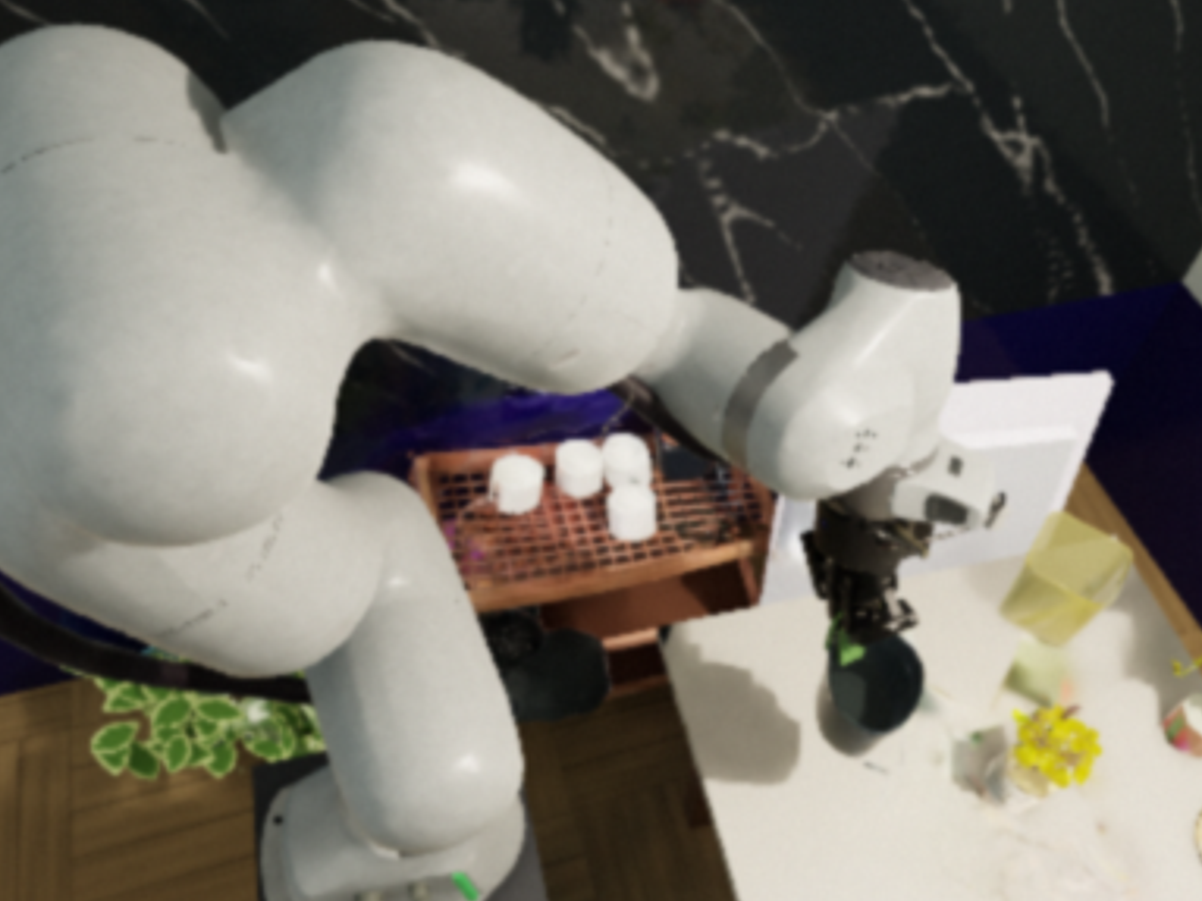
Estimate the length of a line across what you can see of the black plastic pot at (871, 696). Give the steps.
Physical span ≈ 8.5 cm
Opposite edges: (815, 696), (919, 696)
Apparent span = 919 - 815 = 104 px
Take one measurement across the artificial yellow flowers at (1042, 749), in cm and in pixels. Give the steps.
Physical span ≈ 11.3 cm
Opposite edges: (985, 784), (1084, 725)
Apparent span = sqrt((1084 - 985)^2 + (784 - 725)^2) = 115 px
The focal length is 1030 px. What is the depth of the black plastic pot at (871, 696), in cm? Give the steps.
Depth = focal length * physical span / apparent span = 1030 * 8.5 / 104 = 84.2 cm
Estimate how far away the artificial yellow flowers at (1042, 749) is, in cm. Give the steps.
Depth = focal length * physical span / apparent span = 1030 * 11.3 / 115 = 101.2 cm
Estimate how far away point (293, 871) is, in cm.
82.9
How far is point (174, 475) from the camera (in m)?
0.313
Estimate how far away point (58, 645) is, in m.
0.565
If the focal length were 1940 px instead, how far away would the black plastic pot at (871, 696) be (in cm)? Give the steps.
Depth = focal length * physical span / apparent span = 1940 * 8.5 / 104 = 158.6 cm
